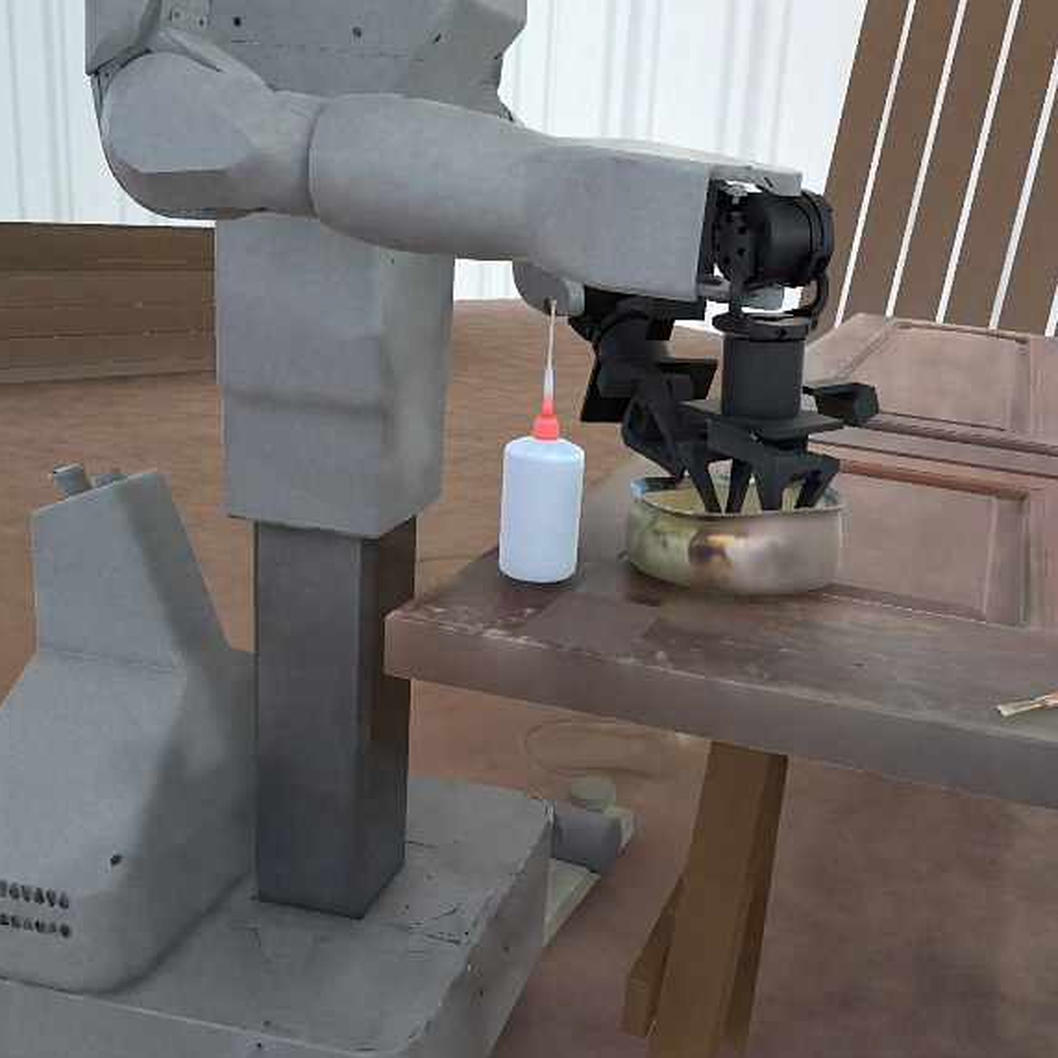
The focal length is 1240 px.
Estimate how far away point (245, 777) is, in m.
1.307
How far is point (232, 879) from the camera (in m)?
1.303
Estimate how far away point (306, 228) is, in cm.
105.9
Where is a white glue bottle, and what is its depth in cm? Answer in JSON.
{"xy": [533, 528], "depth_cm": 82.4}
